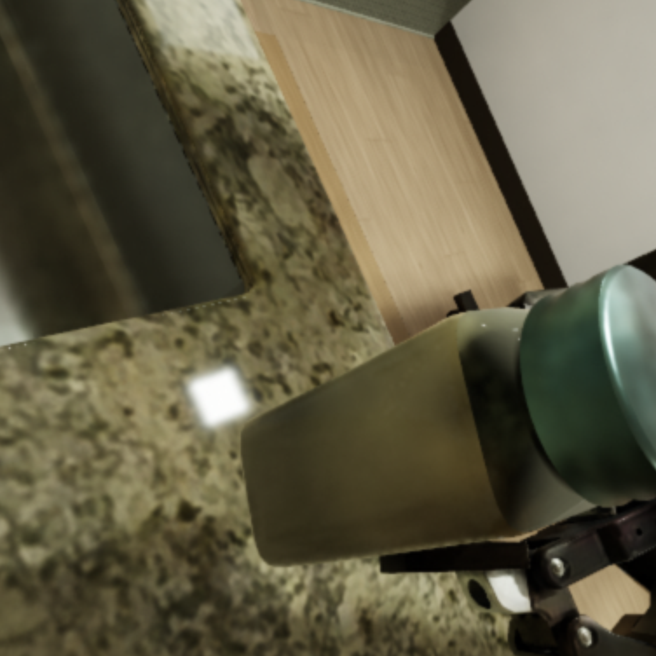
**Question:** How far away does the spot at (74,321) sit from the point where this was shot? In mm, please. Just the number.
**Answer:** 395

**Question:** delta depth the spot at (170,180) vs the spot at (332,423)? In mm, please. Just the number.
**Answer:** 232

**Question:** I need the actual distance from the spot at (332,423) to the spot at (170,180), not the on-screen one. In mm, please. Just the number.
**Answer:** 276

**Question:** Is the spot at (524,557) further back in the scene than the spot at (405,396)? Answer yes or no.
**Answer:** Yes.

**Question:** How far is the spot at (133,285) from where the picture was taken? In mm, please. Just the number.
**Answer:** 424

